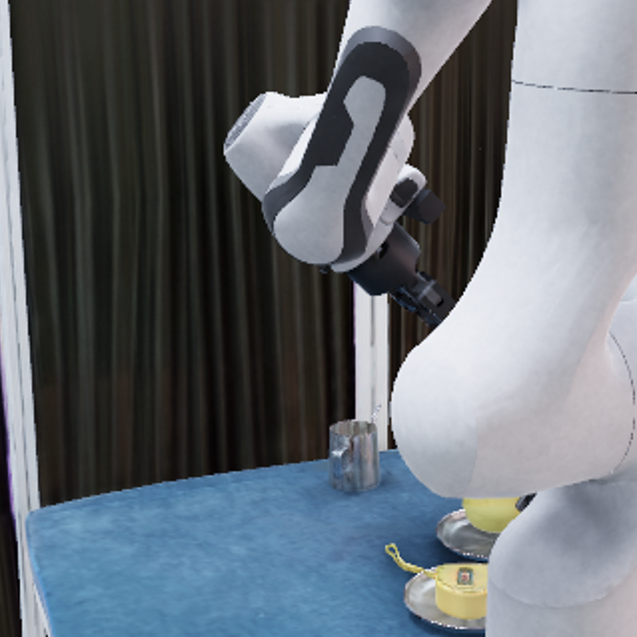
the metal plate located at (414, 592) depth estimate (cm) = 114
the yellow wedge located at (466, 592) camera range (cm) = 108
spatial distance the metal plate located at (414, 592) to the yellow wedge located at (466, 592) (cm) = 8
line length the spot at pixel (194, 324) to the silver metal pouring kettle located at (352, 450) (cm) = 27
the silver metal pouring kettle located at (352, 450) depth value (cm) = 140
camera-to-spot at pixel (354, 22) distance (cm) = 84
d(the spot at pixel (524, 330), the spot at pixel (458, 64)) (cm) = 108
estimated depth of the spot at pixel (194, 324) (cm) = 148
